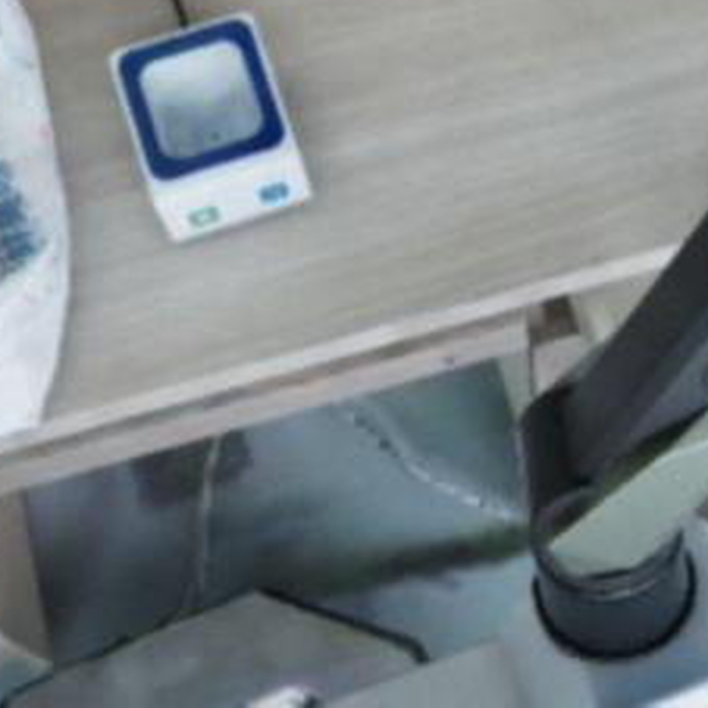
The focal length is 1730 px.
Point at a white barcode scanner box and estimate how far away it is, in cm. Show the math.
Position in the image: (198, 136)
Edges: (177, 31), (240, 222)
Apparent size = √((240 - 177)² + (222 - 31)²) = 201 px
True size ≈ 12.7 cm
Distance from the camera = focal length × true size / apparent size = 1730 × 12.7 / 201 = 109.3 cm
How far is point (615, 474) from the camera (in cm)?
79.2
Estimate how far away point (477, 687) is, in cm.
95.7
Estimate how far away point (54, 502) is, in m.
1.79
